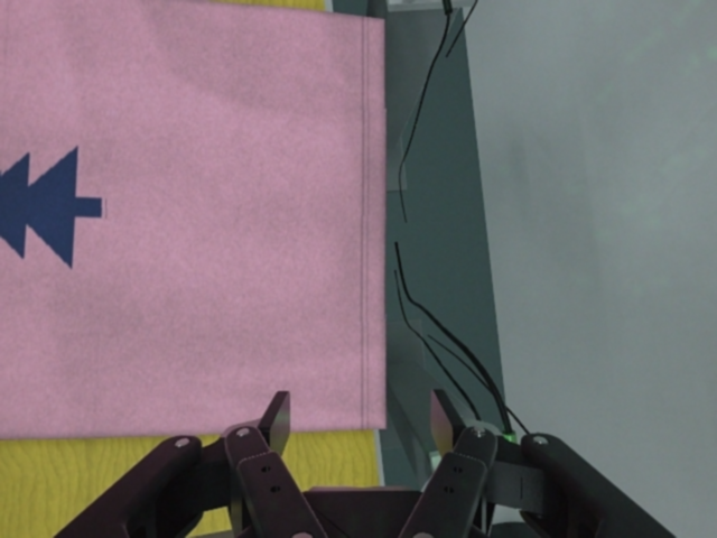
where's the spot at pixel (248, 405) from the tool tip, lateral vertical and depth Answer: 0.082 m to the left, 0.037 m down, 0.077 m forward.
The spot at pixel (94, 274) and the spot at pixel (224, 405), which one is more close to the robot fingers? Answer: The spot at pixel (224, 405).
